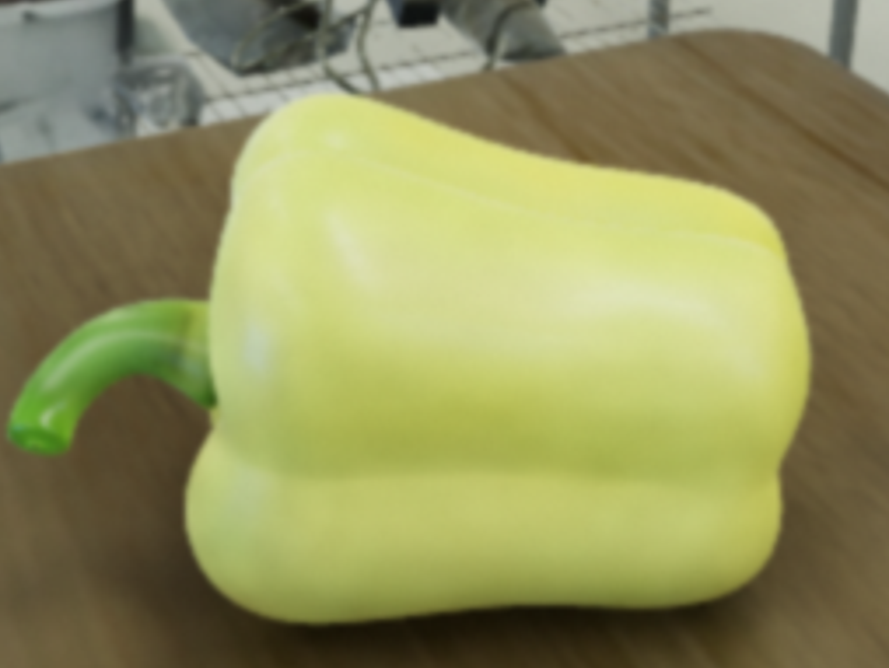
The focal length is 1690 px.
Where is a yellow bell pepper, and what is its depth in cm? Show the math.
Position in the image: (652, 330)
Edge pixels: (121, 307), (776, 474)
Apparent span = √((776 - 121)² + (474 - 307)²) = 676 px
True span ≈ 6.4 cm
Depth = focal length · true span / apparent span = 1690 · 6.4 / 676 = 16.0 cm
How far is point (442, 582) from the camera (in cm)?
15.5
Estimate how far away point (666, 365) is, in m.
0.149
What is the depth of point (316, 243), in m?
0.142
